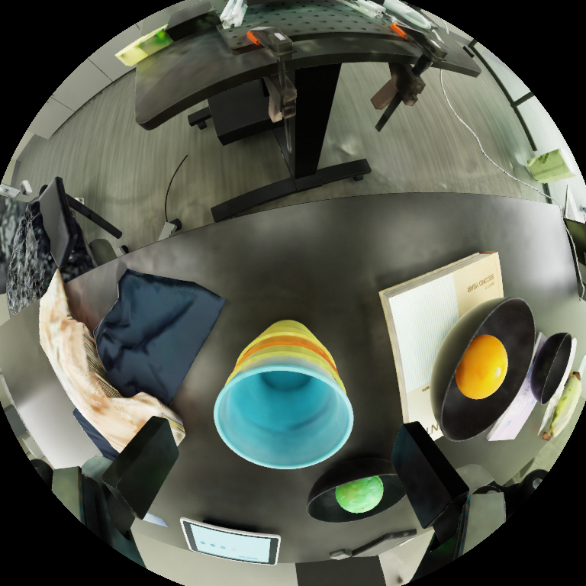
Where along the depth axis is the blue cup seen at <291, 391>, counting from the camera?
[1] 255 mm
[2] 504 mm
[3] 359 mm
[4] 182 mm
4
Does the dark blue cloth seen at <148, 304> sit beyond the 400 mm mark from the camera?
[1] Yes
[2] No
2
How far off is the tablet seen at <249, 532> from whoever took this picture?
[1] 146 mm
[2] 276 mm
2
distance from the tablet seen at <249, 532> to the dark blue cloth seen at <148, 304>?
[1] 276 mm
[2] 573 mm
2
